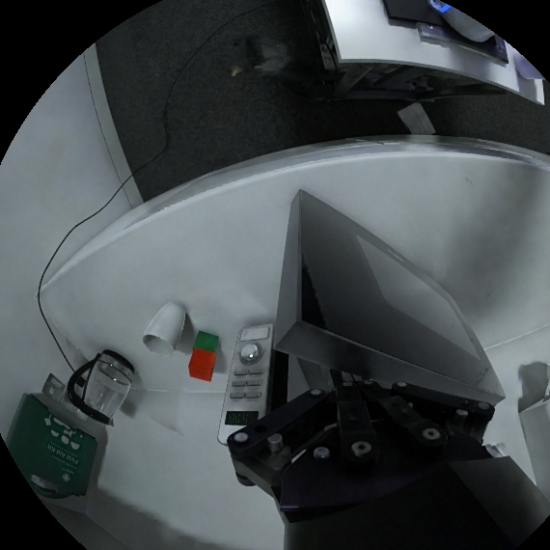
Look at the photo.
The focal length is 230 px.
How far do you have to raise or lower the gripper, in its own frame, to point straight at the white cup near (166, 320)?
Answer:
The up/down move of the end effector in its own frame that lines it up with the white cup near (166, 320) is 0.4 inches down.
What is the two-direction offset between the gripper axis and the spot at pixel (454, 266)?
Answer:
Slide 10.6 inches right and 3.6 inches up.
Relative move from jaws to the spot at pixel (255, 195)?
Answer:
3.8 inches left, 7.3 inches up and 6.2 inches forward to get there.
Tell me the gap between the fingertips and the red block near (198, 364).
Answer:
About 14.3 inches straight-line.
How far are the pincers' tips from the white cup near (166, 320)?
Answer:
Around 13.9 inches, I'd say.
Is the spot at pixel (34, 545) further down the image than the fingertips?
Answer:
Yes.
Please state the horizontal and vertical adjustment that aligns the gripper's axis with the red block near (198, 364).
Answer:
The sideways and vertical offset from the gripper's axis to the red block near (198, 364) is 9.5 inches left and 4.3 inches down.
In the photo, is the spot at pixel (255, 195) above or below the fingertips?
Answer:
In the photo, the spot at pixel (255, 195) is above the fingertips.
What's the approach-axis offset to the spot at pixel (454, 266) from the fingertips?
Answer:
I'd say 8.7 inches.
